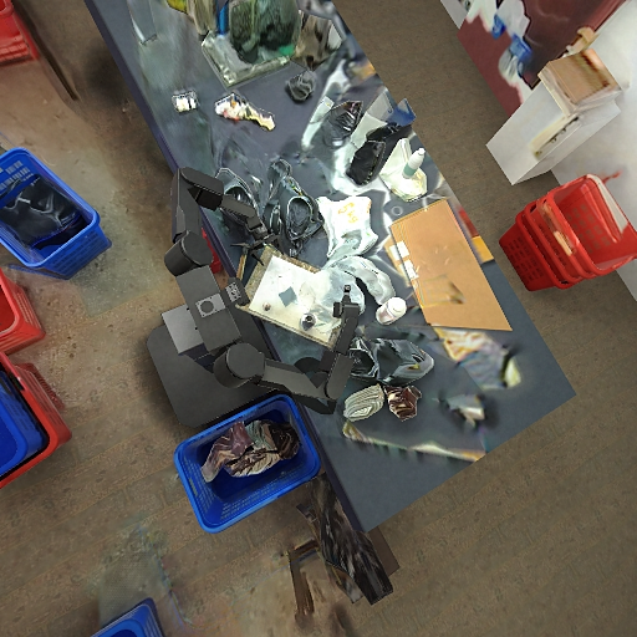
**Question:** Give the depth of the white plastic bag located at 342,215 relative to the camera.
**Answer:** 1.74m

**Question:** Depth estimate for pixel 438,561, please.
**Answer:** 2.22m

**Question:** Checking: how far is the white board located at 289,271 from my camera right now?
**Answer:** 1.70m

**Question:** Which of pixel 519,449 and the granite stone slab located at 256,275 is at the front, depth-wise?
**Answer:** The granite stone slab located at 256,275

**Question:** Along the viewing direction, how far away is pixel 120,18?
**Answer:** 1.90m

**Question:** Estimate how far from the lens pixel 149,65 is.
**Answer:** 1.86m

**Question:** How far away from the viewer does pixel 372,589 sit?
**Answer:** 1.81m

